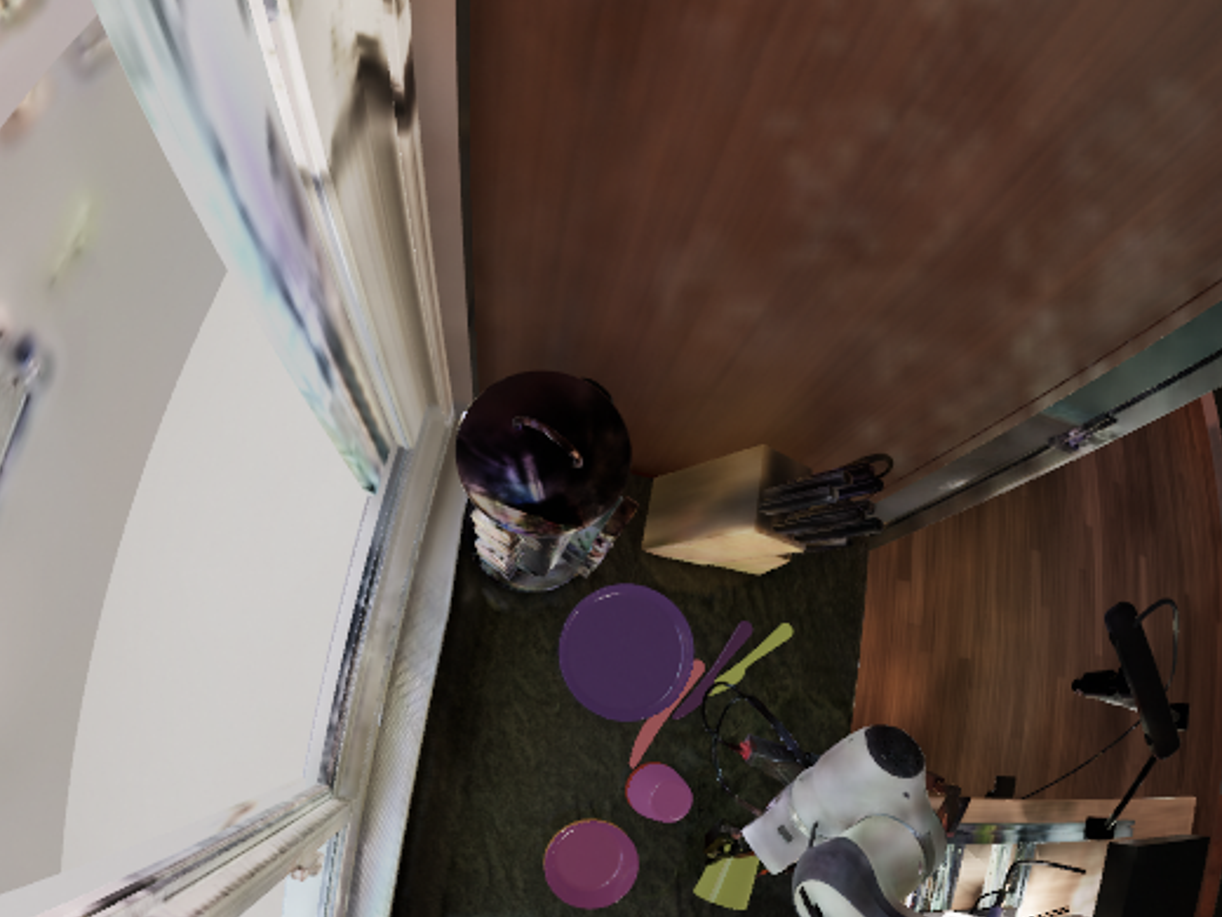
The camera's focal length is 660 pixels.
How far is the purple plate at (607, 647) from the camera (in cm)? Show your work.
Actual size ≈ 18.9 cm
Opposite edges: (626, 583), (626, 721)
Size in pixels = 721 - 583 = 138 px
Depth = focal length · actual size / size in pixels = 660 · 18.9 / 138 = 90.4 cm
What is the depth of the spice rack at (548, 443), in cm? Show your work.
Actual size ≈ 15.3 cm
Opposite edges: (456, 439), (605, 514)
Size in pixels = √((605 - 456)² + (514 - 439)²) = 167 px
Depth = focal length · actual size / size in pixels = 660 · 15.3 / 167 = 60.5 cm
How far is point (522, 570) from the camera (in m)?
0.88
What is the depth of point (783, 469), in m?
0.77
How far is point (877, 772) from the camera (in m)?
0.55
